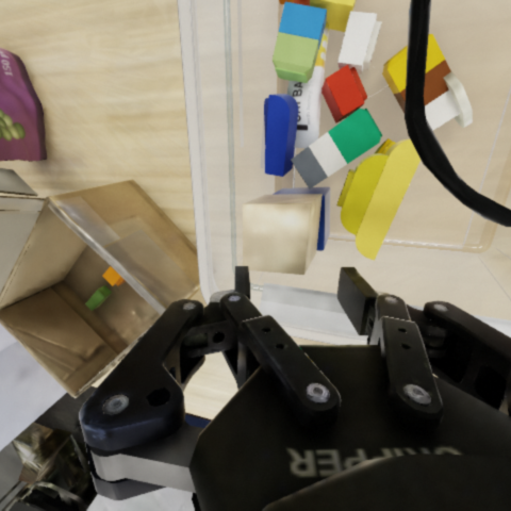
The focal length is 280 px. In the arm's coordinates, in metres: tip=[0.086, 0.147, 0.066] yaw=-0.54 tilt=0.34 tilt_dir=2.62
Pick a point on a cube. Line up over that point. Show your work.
Cube: pixel (279, 237)
Going straight down, the gripper lands at: (304, 250)
Error right in the image ≈ -0.019 m
Error up in the image ≈ 0.007 m
Image right, in the arm's axes = (cos(yaw), sin(yaw)) = (cos(-0.54), sin(-0.54)) = (0.858, -0.514)
Image up, in the arm's axes = (-sin(yaw), cos(yaw)) = (0.514, 0.858)
Move = error right × image right + error up × image up = -0.019 × (0.858, -0.514) + 0.007 × (0.514, 0.858) = (-0.013, 0.016) m
Goal = tip + move = (0.086, 0.147) + (-0.013, 0.016) = (0.073, 0.163) m
Distance to move = √((-0.013)² + 0.016²) = 0.021 m
Lined up before the move (within 0.02 m)? 0.021 ≥ 0.02, so no
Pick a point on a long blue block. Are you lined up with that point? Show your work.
Long blue block: pixel (278, 164)
Going straight down, the gripper lands at: (304, 250)
Error right in the image ≈ -0.037 m
Error up in the image ≈ 0.055 m
Image right, in the arm's axes = (cos(yaw), sin(yaw)) = (cos(-0.54), sin(-0.54)) = (0.858, -0.514)
Image up, in the arm's axes = (-sin(yaw), cos(yaw)) = (0.514, 0.858)
Move = error right × image right + error up × image up = -0.037 × (0.858, -0.514) + 0.055 × (0.514, 0.858) = (-0.003, 0.066) m
Goal = tip + move = (0.086, 0.147) + (-0.003, 0.066) = (0.083, 0.213) m
Distance to move = √((-0.003)² + 0.066²) = 0.066 m
Lined up (within 0.02 m)? 0.066 ≥ 0.02, so no
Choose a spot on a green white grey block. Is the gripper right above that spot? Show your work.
Green white grey block: pixel (355, 127)
Going straight down, the gripper lands at: (304, 250)
Error right in the image ≈ 0.023 m
Error up in the image ≈ 0.086 m
Image right, in the arm's axes = (cos(yaw), sin(yaw)) = (cos(-0.54), sin(-0.54)) = (0.858, -0.514)
Image up, in the arm's axes = (-sin(yaw), cos(yaw)) = (0.514, 0.858)
Move = error right × image right + error up × image up = 0.023 × (0.858, -0.514) + 0.086 × (0.514, 0.858) = (0.064, 0.062) m
Goal = tip + move = (0.086, 0.147) + (0.064, 0.062) = (0.150, 0.209) m
Distance to move = √(0.064² + 0.062²) = 0.089 m
Lined up (within 0.02 m)? 0.089 ≥ 0.02, so no
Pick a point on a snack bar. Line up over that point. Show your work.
Snack bar: pixel (301, 91)
Going straight down, the gripper lands at: (304, 250)
Error right in the image ≈ -0.026 m
Error up in the image ≈ 0.115 m
Image right, in the arm's axes = (cos(yaw), sin(yaw)) = (cos(-0.54), sin(-0.54)) = (0.858, -0.514)
Image up, in the arm's axes = (-sin(yaw), cos(yaw)) = (0.514, 0.858)
Move = error right × image right + error up × image up = -0.026 × (0.858, -0.514) + 0.115 × (0.514, 0.858) = (0.037, 0.112) m
Goal = tip + move = (0.086, 0.147) + (0.037, 0.112) = (0.123, 0.259) m
Distance to move = √(0.037² + 0.112²) = 0.118 m
Lined up before the move (within 0.02 m)? 0.118 ≥ 0.02, so no
